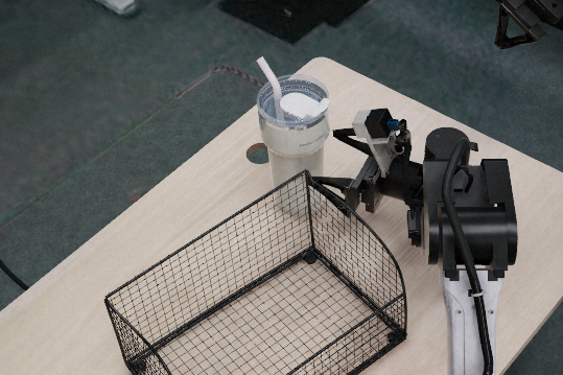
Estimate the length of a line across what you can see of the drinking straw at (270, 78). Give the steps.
Actual size ≈ 6.3 cm
Endpoints: (260, 57), (280, 97)
Size in pixels = √((280 - 260)² + (97 - 57)²) = 45 px
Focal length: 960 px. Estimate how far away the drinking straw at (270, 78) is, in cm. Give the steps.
Distance = focal length · actual size / size in pixels = 960 · 6.3 / 45 = 134.4 cm
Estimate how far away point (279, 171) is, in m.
1.39
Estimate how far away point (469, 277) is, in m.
0.98
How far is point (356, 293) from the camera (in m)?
1.34
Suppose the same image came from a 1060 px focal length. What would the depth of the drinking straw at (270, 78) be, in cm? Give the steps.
Distance = focal length · actual size / size in pixels = 1060 · 6.3 / 45 = 148.4 cm
